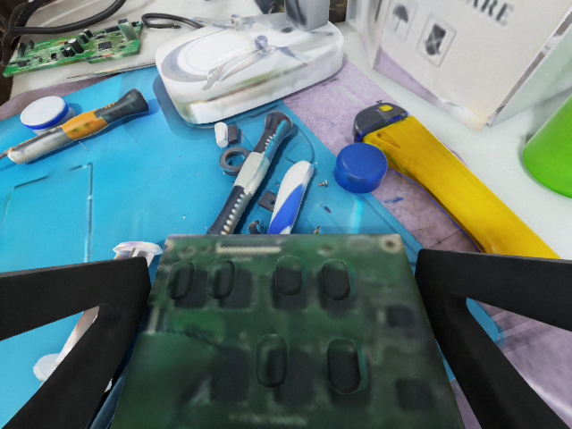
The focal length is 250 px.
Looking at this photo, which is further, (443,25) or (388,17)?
(388,17)

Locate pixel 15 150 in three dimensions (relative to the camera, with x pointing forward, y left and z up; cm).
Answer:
(17.8, 19.2, 4.5)

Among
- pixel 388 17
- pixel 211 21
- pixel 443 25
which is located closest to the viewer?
pixel 443 25

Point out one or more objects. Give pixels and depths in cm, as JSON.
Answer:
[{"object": "black cord", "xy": [62, 28], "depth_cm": 29.3}, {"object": "yellow utility knife", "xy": [404, 147], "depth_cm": 15.3}, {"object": "green circuit board", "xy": [71, 49], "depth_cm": 26.1}, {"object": "white stereo microscope", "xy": [188, 70], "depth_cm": 18.9}]

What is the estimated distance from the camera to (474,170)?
0.540ft

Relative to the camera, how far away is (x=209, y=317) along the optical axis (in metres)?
0.07

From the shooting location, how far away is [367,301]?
0.228ft

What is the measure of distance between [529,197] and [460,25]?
0.372 ft

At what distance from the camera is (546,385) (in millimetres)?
105

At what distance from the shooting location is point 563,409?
0.10 meters

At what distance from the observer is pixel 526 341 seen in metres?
0.11

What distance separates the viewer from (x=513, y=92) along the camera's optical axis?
17.1cm

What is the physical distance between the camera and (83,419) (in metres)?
0.05

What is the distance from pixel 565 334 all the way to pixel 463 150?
115 mm

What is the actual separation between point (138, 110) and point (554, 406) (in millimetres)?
291

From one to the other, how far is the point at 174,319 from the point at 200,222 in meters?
0.09

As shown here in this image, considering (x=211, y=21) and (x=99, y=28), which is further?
(x=99, y=28)

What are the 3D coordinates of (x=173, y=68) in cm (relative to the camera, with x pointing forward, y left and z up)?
(19.1, 8.6, 11.2)
